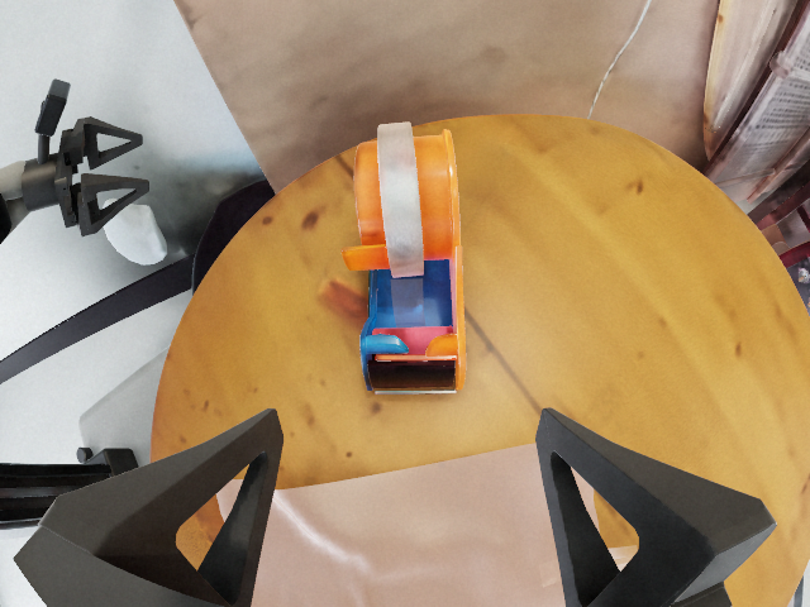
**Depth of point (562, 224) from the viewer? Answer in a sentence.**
The camera is separated from point (562, 224) by 26.4 centimeters.

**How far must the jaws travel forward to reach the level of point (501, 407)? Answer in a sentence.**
In the gripper's forward direction, the gap from the tips to point (501, 407) measures 9.5 centimeters.

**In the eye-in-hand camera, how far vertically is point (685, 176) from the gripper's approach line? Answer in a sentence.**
In the wrist camera image, the vertical offset of point (685, 176) from the gripper's pointing line is 8.9 centimeters up.

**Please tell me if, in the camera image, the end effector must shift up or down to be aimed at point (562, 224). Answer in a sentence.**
In the wrist camera frame, the gripper points at point (562, 224) by going up.

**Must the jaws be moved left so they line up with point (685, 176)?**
no

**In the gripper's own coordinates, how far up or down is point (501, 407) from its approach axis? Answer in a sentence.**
In the gripper's frame, the vertical correction needed to align with point (501, 407) is 7.1 centimeters down.

